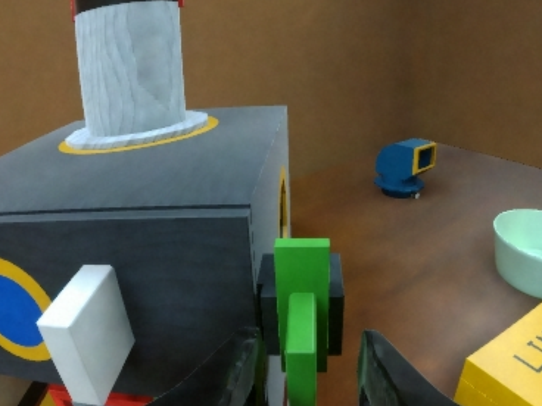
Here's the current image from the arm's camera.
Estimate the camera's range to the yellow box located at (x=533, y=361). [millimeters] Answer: Estimated at 196 mm.
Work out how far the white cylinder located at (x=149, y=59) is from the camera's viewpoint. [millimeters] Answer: That's 162 mm.
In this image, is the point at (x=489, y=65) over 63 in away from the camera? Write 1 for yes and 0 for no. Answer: 0
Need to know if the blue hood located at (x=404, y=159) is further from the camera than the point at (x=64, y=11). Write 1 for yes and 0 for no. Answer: 1
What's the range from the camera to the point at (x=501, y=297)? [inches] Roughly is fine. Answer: The point at (x=501, y=297) sits about 13 in away.
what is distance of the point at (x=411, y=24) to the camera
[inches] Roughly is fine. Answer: Looks like 29 in.
